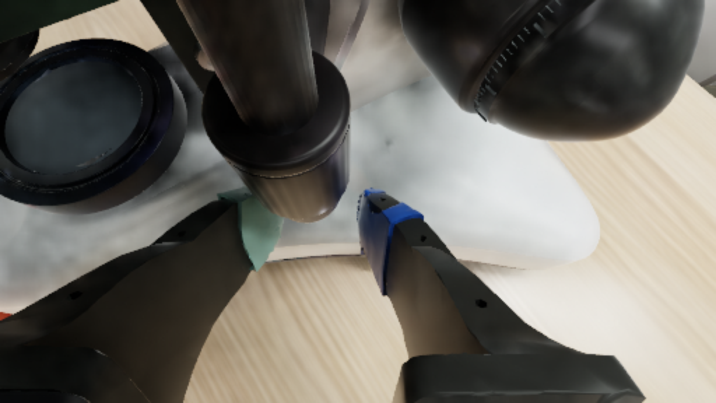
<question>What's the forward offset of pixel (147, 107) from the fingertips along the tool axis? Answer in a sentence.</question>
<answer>Moving straight along its axis, the tool tip reaches the level of pixel (147, 107) after 0.7 cm.</answer>
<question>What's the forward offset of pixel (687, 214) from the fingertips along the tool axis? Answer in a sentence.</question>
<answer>Moving straight along its axis, the tool tip reaches the level of pixel (687, 214) after 5.3 cm.</answer>
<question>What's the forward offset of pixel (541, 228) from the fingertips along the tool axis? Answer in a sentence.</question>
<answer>Moving straight along its axis, the tool tip reaches the level of pixel (541, 228) after 0.6 cm.</answer>
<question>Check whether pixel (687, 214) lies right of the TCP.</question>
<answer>yep</answer>
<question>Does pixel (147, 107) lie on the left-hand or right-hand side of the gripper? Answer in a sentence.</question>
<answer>From the hand's current position, pixel (147, 107) is to the left.</answer>
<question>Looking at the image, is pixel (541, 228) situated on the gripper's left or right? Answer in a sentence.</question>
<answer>To line up with pixel (541, 228), the gripper must shift right.</answer>
